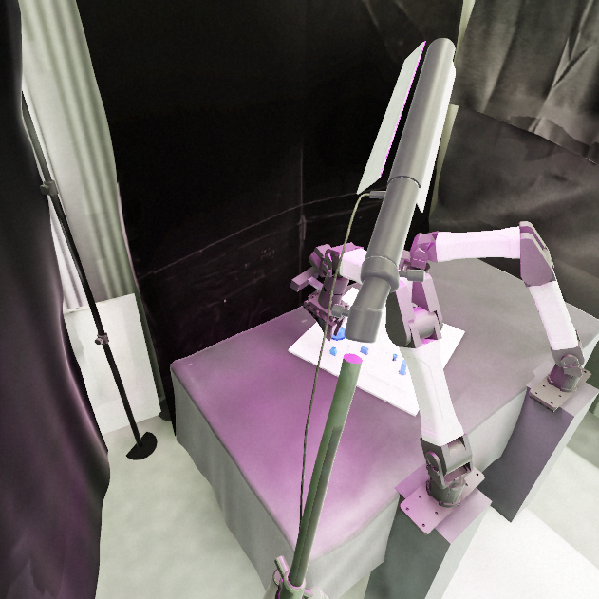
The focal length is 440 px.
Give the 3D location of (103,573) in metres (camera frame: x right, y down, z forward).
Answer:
(-0.653, 0.910, 1.476)

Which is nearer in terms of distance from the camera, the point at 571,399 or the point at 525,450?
the point at 571,399

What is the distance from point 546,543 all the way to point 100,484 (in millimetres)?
1509

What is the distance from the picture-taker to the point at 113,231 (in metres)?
1.502

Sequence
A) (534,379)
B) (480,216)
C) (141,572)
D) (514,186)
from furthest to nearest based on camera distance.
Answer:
(480,216)
(514,186)
(141,572)
(534,379)

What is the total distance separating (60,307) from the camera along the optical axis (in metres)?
1.379

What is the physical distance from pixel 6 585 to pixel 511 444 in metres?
1.294

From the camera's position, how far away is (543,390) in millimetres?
1185

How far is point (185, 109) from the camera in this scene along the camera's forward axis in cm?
127.8

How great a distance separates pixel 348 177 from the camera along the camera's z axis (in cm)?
196.4

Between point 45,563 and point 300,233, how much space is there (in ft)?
4.704

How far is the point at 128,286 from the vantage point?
165.1 centimetres

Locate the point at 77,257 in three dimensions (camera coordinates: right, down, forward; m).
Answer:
(-0.682, -0.130, 1.314)

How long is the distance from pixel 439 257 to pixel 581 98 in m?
1.126

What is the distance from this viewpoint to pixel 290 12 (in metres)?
1.413

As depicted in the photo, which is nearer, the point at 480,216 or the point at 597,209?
the point at 597,209

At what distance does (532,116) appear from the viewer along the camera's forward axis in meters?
1.832
